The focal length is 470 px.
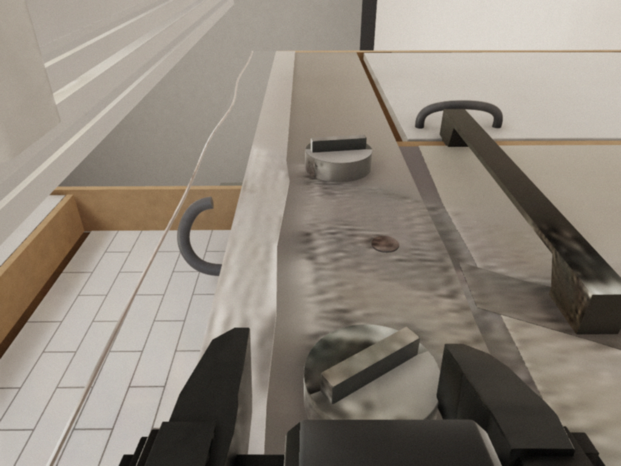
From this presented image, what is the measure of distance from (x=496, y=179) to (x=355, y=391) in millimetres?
157

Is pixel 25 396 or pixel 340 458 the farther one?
pixel 25 396

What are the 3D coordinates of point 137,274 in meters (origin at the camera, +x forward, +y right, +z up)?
(0.646, -0.237, -0.057)

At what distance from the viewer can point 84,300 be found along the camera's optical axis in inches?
23.62

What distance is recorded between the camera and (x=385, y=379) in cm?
14.2

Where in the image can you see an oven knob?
(350,149)

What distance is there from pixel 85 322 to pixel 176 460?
0.54 meters

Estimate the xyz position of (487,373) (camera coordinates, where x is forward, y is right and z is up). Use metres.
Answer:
(0.113, 0.043, -0.034)

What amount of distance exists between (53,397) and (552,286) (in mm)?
479

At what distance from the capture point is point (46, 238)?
2.073 feet

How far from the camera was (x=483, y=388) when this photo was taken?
10.7 cm

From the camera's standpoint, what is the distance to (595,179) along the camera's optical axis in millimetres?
288

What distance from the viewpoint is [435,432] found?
0.205 ft

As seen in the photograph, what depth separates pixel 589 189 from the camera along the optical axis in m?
0.28

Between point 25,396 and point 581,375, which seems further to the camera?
point 25,396

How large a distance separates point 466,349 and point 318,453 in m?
0.08

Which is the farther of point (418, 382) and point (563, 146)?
point (563, 146)

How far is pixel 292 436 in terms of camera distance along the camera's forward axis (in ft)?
0.21
